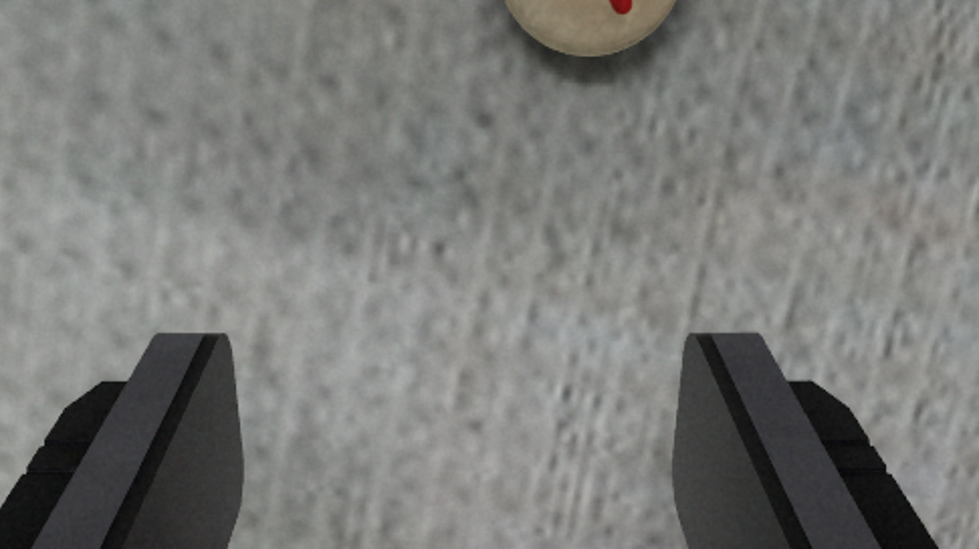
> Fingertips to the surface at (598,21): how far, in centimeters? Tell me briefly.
About 6 centimeters from the surface at (598,21).
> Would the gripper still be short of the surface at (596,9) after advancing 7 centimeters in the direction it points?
Nope.
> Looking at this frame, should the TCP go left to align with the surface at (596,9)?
Nope.
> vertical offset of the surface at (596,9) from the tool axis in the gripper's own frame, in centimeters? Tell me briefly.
Looks like 3 centimeters up.
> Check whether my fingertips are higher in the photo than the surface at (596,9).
Nope.
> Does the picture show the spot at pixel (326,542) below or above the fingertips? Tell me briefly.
The spot at pixel (326,542) appears below the fingertips in the picture.
